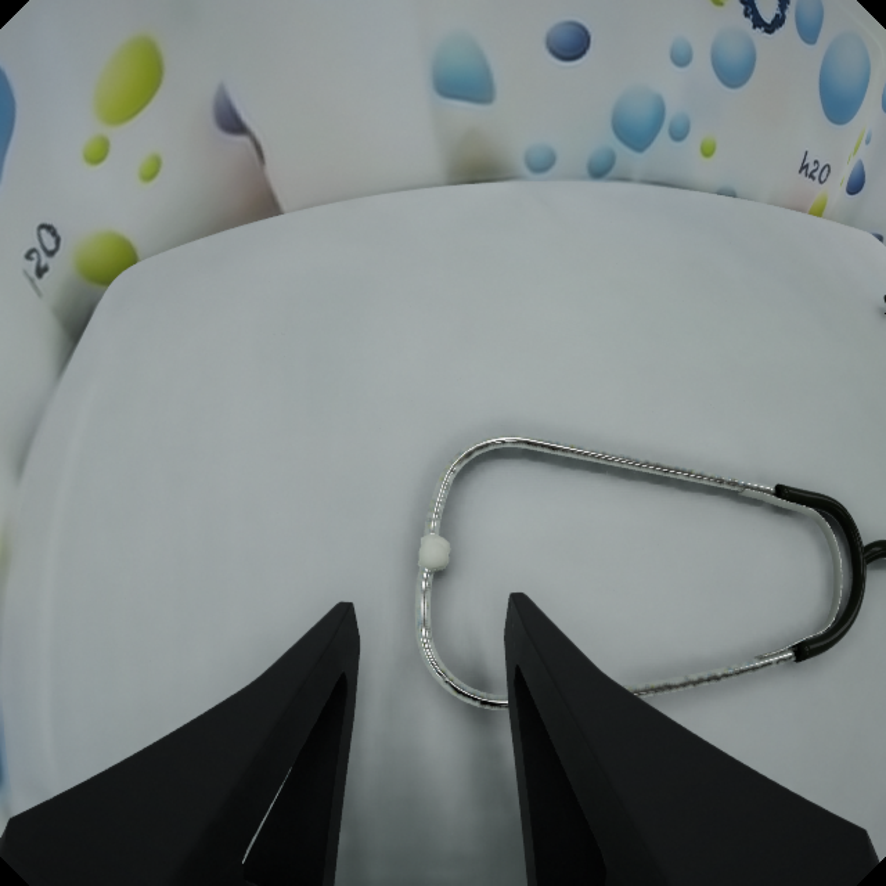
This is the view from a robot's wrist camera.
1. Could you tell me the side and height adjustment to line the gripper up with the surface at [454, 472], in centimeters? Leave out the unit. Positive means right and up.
(0.6, 0.6)
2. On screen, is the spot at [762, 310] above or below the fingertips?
above
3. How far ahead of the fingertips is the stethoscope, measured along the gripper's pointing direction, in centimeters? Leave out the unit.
3.3
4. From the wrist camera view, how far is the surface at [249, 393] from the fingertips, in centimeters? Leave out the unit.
12.7
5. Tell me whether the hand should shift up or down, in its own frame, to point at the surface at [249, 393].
up
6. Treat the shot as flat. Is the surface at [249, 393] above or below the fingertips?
above
